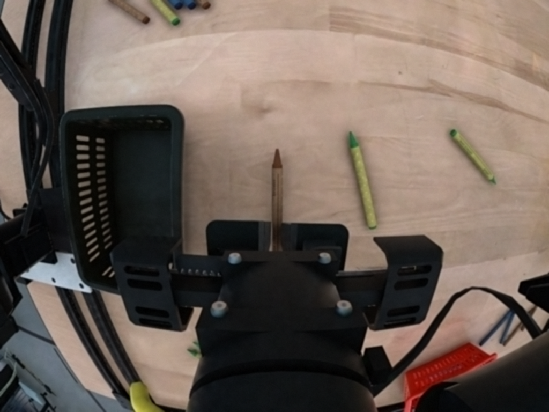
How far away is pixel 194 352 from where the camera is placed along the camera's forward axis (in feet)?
0.92

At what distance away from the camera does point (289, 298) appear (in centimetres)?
7.8

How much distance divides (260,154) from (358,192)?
94 millimetres

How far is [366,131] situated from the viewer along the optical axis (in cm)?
21.0

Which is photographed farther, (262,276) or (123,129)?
(123,129)

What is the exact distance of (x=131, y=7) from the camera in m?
0.17

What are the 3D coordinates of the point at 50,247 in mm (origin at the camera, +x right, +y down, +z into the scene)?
(-235, 43, 196)

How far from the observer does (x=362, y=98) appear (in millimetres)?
201

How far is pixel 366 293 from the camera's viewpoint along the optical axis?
4.70 inches

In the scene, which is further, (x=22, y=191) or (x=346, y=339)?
(x=22, y=191)

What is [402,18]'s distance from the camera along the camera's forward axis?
0.578 ft

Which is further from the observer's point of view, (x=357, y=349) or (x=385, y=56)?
(x=385, y=56)

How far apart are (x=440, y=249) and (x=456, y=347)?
13.36 inches

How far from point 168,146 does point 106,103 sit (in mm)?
84

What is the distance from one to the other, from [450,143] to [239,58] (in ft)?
0.70

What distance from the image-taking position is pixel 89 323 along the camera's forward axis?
283 millimetres

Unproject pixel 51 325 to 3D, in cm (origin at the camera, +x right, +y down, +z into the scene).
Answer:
(-38.7, 20.8, 29.4)
